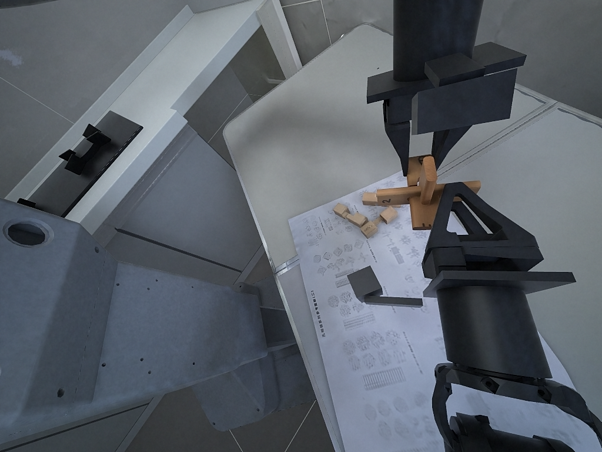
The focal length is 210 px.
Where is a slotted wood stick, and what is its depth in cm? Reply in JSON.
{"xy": [427, 164], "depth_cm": 18.9}
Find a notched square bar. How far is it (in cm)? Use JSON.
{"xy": [354, 219], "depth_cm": 39.8}
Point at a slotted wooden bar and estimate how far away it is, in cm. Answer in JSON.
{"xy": [383, 196], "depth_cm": 23.0}
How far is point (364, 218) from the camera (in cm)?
39.1
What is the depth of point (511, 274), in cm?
13.1
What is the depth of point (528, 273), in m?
0.129
